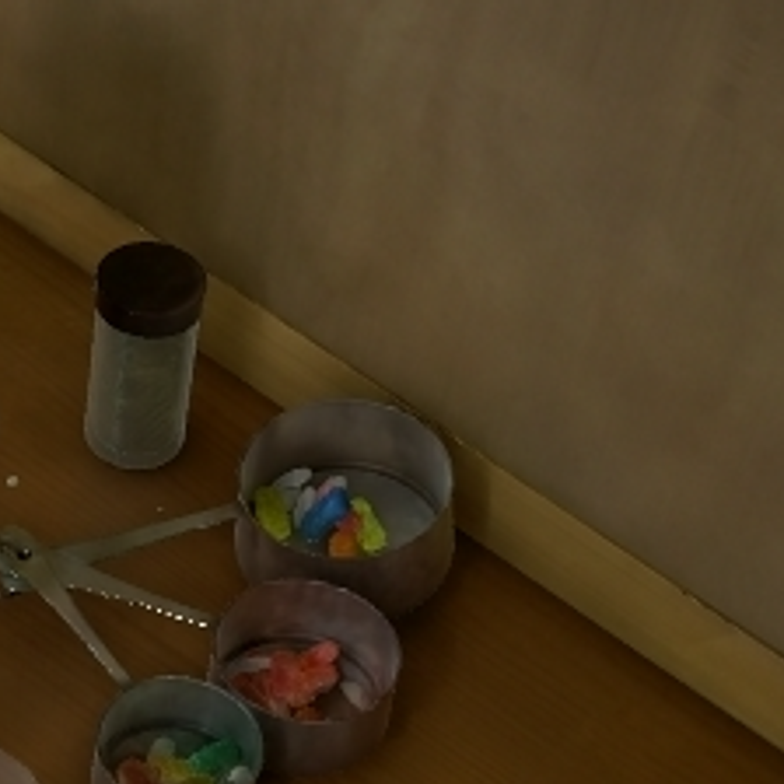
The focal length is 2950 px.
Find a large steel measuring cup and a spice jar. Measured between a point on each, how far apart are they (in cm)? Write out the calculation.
Large steel measuring cup: pixel (341, 428), depth ≈ 118.1 cm
Spice jar: pixel (159, 383), depth ≈ 116.5 cm
Difference in the image plane ≈ 7.6 cm
Depth difference = 118.1 - 116.5 = 1.6 cm
Distance = sqrt(difference in the image plane^2 + depth difference^2) = sqrt(7.6^2 + 1.6^2) = 7.8 cm
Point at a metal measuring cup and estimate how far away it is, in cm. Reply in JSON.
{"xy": [330, 740], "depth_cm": 108.3}
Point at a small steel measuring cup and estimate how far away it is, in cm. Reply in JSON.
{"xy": [120, 722], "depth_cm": 109.7}
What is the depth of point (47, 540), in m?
1.17
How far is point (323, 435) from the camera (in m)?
1.18
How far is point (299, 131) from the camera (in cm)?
114.6
